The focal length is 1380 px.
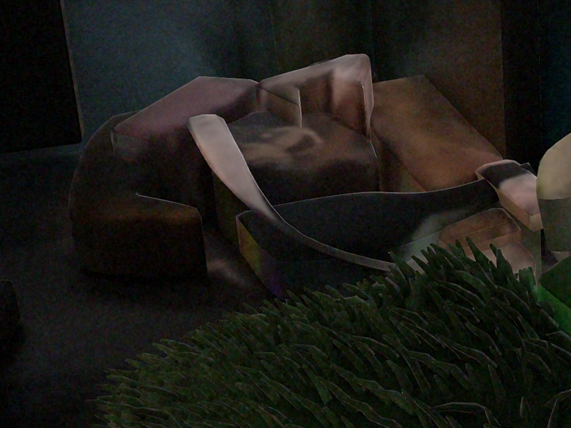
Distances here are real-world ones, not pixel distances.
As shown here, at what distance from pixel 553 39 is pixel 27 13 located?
8.74 inches

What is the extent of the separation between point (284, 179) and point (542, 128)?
0.117 meters

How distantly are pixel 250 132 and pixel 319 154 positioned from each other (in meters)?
0.043

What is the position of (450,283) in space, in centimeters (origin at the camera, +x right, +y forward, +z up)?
(5.1, 42.8, -2.2)

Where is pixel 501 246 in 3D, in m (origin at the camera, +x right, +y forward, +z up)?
(0.085, 0.543, -0.013)

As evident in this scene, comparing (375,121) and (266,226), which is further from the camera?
(375,121)

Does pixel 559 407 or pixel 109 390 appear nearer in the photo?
pixel 559 407

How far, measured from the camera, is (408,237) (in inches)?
21.90

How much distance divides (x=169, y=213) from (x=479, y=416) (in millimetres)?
242

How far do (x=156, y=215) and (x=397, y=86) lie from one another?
15.1cm

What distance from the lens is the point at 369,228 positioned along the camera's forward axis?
56.8 centimetres

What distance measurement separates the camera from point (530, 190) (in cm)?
53.9

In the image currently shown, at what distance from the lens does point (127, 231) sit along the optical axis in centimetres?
60.3

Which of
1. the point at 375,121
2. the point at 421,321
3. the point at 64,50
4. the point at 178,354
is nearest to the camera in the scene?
the point at 421,321

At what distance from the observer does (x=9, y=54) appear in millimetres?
543

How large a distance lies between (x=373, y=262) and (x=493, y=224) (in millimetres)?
50

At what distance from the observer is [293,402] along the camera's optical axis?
1.325 feet

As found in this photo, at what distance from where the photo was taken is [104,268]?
0.618m

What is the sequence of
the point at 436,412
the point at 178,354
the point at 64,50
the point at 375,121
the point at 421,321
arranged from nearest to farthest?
1. the point at 436,412
2. the point at 421,321
3. the point at 178,354
4. the point at 64,50
5. the point at 375,121

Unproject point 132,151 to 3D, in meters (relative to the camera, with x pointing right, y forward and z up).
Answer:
(-0.073, 0.654, 0.030)

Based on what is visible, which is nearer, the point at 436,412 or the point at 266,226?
the point at 436,412

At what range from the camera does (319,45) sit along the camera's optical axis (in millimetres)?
721

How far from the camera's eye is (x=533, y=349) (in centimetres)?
40.5
